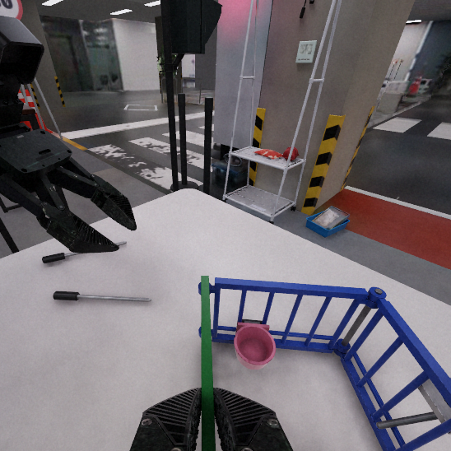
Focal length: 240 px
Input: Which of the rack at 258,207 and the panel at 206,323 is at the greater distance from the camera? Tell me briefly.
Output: The rack is the more distant one.
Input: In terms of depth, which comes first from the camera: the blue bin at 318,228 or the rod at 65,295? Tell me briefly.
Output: The rod is nearer.
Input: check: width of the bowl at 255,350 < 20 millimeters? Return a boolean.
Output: false
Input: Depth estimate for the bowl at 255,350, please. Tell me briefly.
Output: Maybe 263 millimeters.
